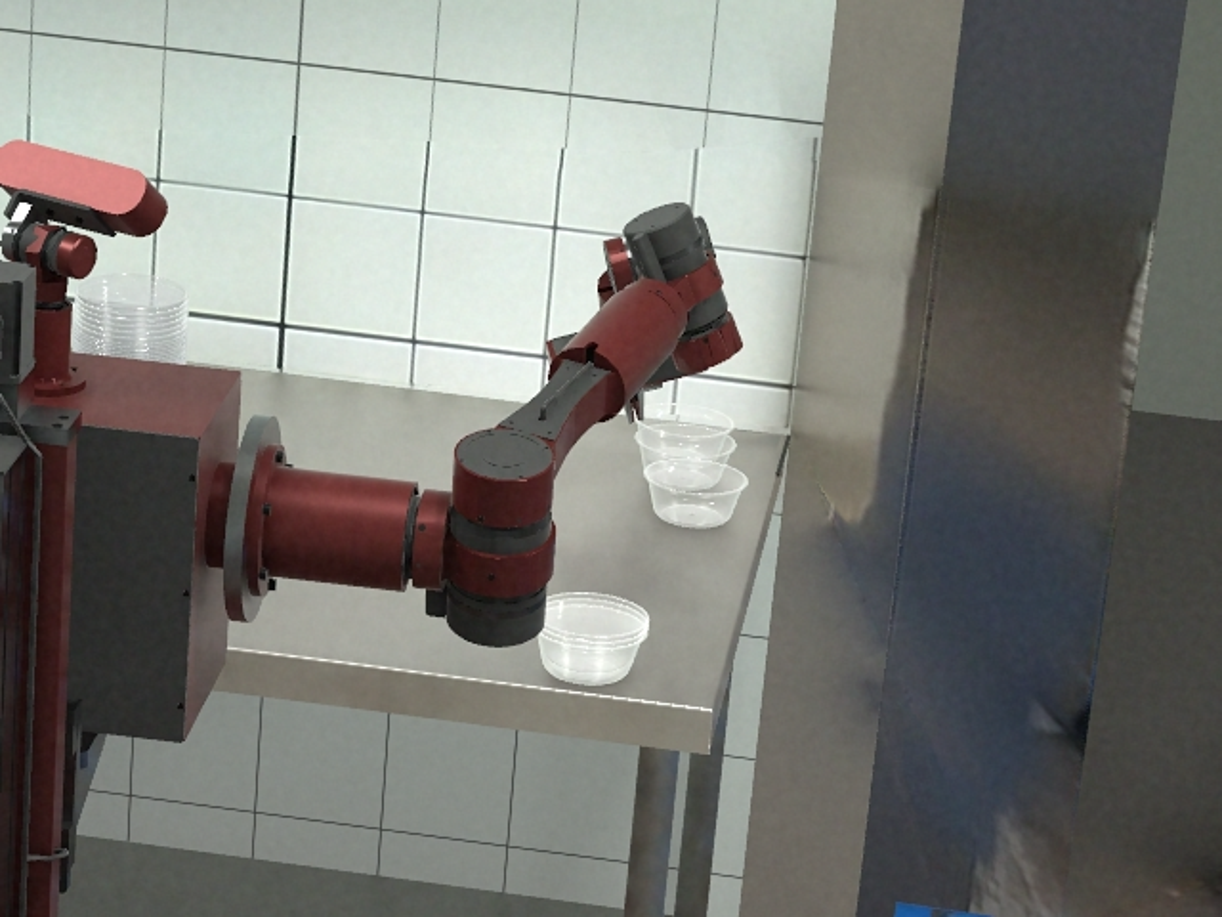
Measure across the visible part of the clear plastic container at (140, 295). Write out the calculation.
Real size ~ 10.7 cm
Edge pixels: (76, 293), (189, 293)
Size in pixels = 189 - 76 = 113 px
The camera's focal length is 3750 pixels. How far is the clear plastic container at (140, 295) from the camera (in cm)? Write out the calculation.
Depth = focal length * real size / size in pixels = 3750 * 10.7 / 113 = 355.1 cm
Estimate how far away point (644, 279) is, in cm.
334.9
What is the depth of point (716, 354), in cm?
340.7
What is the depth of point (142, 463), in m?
3.055
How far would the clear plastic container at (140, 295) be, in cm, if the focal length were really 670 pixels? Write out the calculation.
Depth = focal length * real size / size in pixels = 670 * 10.7 / 113 = 63.4 cm
